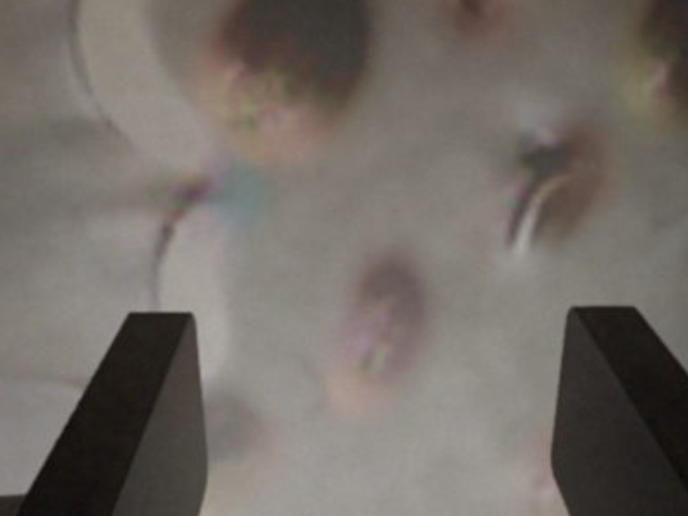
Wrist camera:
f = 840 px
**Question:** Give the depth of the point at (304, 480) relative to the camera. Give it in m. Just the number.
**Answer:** 0.194

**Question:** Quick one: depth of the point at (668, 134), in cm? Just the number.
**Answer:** 19.4

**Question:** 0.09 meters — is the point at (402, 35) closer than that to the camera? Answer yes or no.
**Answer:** no

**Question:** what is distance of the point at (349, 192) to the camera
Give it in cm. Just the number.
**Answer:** 18.9

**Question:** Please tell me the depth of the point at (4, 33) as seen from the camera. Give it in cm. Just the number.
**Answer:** 18.0

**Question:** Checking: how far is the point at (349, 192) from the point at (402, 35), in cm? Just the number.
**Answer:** 3.6

